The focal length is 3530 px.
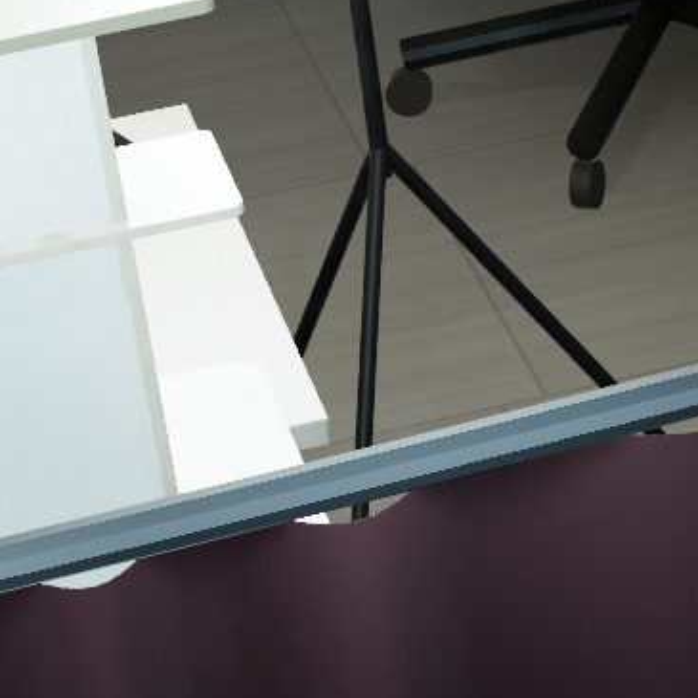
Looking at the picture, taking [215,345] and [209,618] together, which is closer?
[209,618]

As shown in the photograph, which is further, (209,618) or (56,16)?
(56,16)

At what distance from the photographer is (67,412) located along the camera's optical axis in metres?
2.23

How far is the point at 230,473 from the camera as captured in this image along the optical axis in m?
2.41

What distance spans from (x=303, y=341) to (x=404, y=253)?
1.872 feet

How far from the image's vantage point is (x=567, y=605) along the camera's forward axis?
150.4 centimetres

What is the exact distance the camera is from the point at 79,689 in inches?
56.25

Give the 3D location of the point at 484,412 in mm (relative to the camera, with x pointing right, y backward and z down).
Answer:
(137, -3568, 64)

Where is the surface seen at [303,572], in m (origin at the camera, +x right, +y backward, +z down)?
(-0.019, -1.439, 0.091)

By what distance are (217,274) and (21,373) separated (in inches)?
29.67

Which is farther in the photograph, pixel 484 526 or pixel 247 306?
pixel 247 306

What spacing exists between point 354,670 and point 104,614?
112 mm

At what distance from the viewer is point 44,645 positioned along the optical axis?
1.43m

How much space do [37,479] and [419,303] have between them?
1581 mm

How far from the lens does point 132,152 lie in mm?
2250

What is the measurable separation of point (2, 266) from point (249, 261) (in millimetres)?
805

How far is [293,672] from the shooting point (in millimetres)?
1470

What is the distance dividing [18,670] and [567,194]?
2.58 metres

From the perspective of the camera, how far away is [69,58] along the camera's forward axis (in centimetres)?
211.1

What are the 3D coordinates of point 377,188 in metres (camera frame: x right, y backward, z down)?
(0.025, -3.129, -0.142)

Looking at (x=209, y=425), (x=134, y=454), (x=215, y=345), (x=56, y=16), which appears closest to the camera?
(x=56, y=16)

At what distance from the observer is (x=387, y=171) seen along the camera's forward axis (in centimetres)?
314.2

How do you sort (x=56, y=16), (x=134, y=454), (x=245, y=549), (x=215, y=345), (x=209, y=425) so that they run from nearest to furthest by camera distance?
(x=245, y=549)
(x=56, y=16)
(x=134, y=454)
(x=209, y=425)
(x=215, y=345)
